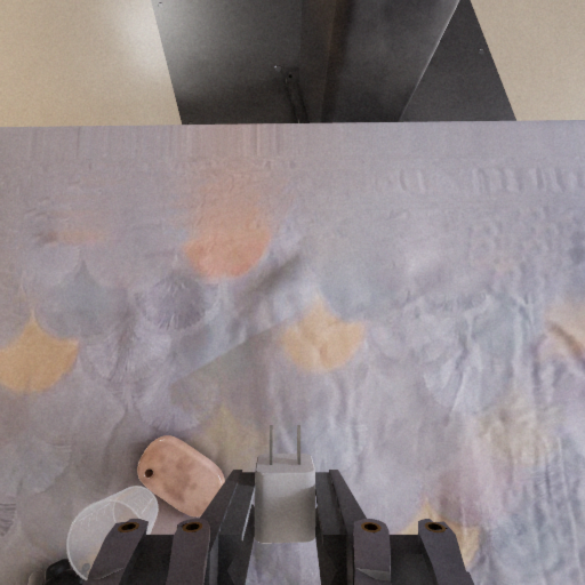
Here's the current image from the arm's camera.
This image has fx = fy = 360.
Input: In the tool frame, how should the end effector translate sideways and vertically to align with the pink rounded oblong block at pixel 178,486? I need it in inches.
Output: left by 2.7 inches, then down by 0.7 inches
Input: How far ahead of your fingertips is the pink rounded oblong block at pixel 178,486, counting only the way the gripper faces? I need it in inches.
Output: 2.4 inches
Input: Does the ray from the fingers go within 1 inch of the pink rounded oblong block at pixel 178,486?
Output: no
